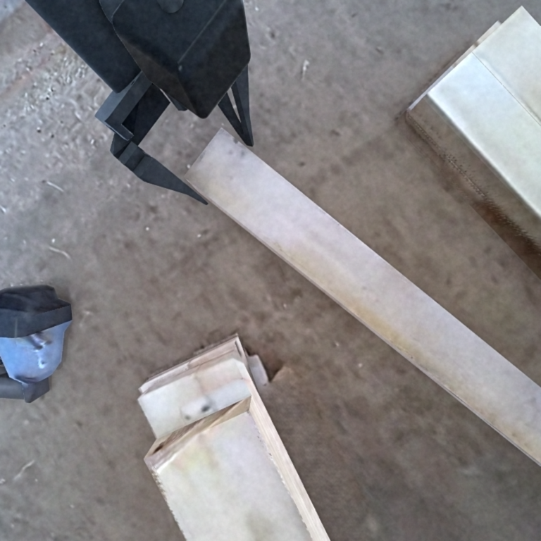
**Please verify whether the lens is less than 9 cm from the spot at (201, 411). True or false?**
False.

**What's the depth of the pale wooden board at (465, 365) in this frame? Round it.**
21 cm.

**What is the distance between the camera and the spot at (172, 18)? Round it.**
About 6 cm from the camera.

**Along the viewing direction, how far away is the spot at (98, 22)? Round it.**
Its depth is about 9 cm.

**From where this photo was taken, how far away is the spot at (58, 359)? Round it.**
Estimated at 25 cm.

**The pale wooden board at (465, 365) to the spot at (262, 476), how far? Round it.**
It's about 28 cm.

**Tell me the distance from the viewpoint to the spot at (262, 476). Round it.**
The spot at (262, 476) sits about 19 cm away.

